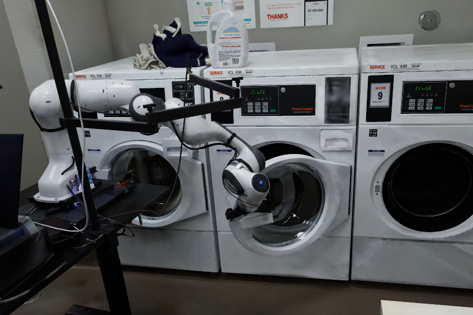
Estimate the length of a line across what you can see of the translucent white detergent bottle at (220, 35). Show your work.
Physical size ≈ 18.8 cm
Endpoints: (206, 36), (247, 34)
Size in the image = √((247 − 206)² + (36 − 34)²) = 41 px
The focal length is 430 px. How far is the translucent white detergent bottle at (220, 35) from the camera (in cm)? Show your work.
Depth = focal length × physical size / size in the image = 430 × 18.8 / 41 = 197.2 cm
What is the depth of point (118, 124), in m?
1.175
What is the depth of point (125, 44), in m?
2.745
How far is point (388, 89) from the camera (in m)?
1.827
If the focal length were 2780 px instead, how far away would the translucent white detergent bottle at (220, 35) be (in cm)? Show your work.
Depth = focal length × physical size / size in the image = 2780 × 18.8 / 41 = 1274.7 cm
